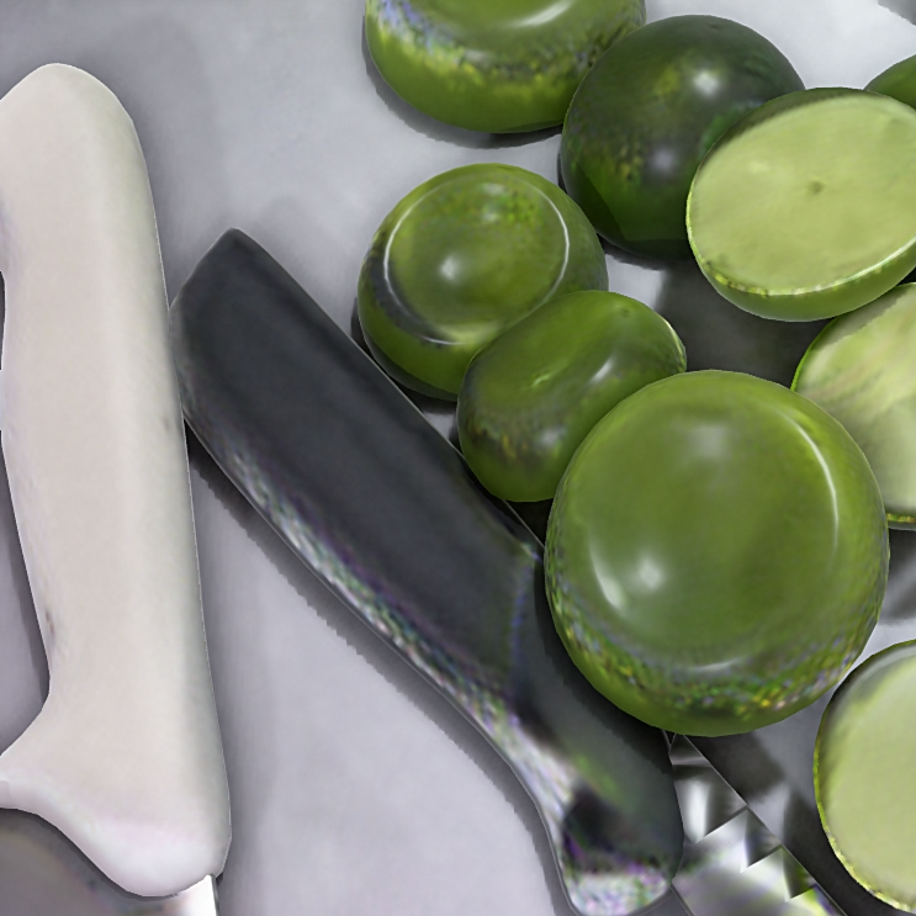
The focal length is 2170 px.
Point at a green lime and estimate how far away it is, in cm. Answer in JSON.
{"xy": [716, 587], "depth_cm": 32.1}
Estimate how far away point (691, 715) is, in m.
0.319
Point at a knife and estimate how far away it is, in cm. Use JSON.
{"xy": [275, 418], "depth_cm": 34.9}
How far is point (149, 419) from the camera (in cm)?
34.4
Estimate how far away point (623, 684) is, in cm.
32.1
